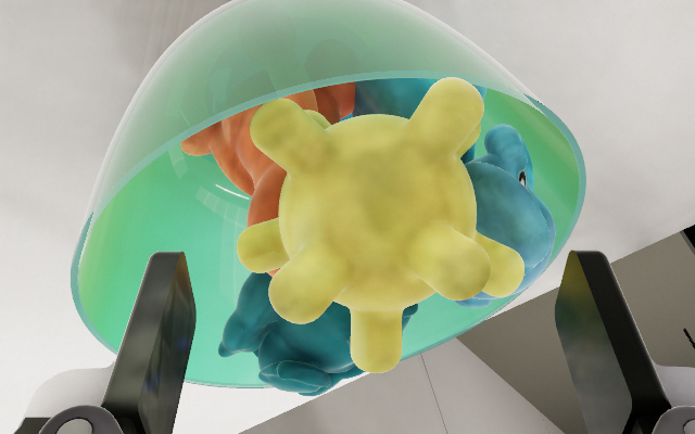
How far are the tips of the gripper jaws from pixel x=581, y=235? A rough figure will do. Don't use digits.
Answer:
Twenty-seven centimetres
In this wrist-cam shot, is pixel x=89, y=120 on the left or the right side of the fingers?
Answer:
Left
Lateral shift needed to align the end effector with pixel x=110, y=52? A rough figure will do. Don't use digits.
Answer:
Left: eight centimetres
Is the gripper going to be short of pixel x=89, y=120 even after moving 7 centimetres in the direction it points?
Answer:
Yes
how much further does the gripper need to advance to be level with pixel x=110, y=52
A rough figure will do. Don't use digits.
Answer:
Ten centimetres
